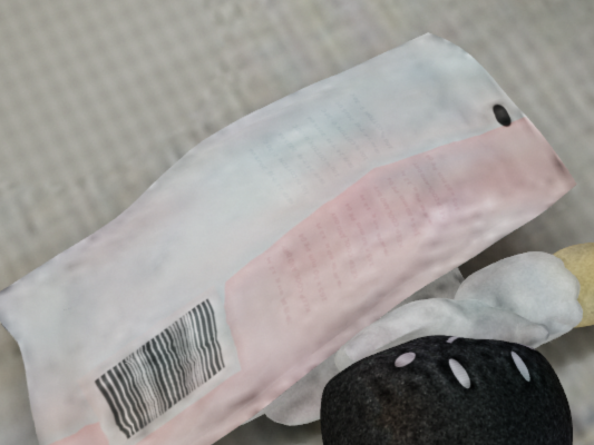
Query: Given 200 millimetres, is point x=61, y=288 nearer the camera than that? True or false?
Result: false
Query: Quick one: point x=577, y=408 nearer the lens than point x=187, y=15? True or false?
Result: true
Query: Find the distance between point x=327, y=111 and the camera. Report lengths in mm. Number only.
Result: 485
Query: What is the Euclidean distance between point x=327, y=111 and point x=577, y=408? Report lengths in mm. Number only.
Result: 139
Query: Checking: how far is point x=173, y=371 from my camera right now? Report lengths in mm. Number only.
Result: 445
Query: Point x=500, y=22 is how far from the camera? Report lengths in mm. Number only.
Result: 548
Query: Distance, point x=173, y=371 to point x=187, y=15? Report lengths in mm. Number only.
Result: 182
Query: Between point x=285, y=315 and point x=500, y=22, how far is it? Report lengths in mm. Number only.
Result: 178
